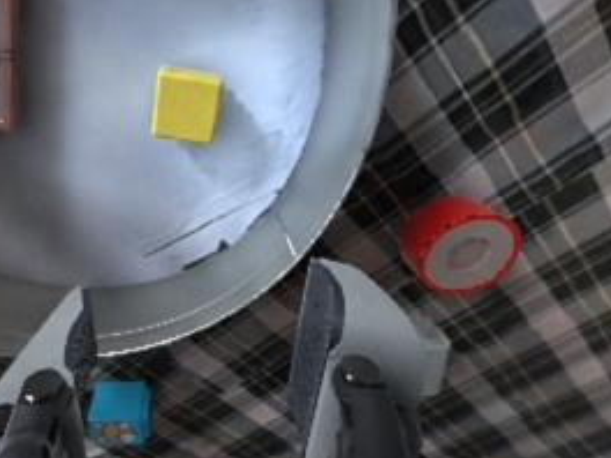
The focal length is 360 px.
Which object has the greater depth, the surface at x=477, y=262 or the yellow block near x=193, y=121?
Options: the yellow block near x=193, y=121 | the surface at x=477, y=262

the surface at x=477, y=262

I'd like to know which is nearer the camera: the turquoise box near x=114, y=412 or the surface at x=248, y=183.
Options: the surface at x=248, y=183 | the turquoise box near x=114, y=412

the surface at x=248, y=183

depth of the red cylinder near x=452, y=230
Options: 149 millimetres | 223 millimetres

223 millimetres

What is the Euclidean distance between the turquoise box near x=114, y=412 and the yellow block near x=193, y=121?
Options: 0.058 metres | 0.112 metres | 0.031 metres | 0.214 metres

0.214 metres

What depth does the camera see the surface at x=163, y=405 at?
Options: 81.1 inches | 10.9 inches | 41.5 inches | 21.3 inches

10.9 inches

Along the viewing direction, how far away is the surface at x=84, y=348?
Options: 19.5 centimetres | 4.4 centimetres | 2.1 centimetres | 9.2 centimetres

9.2 centimetres

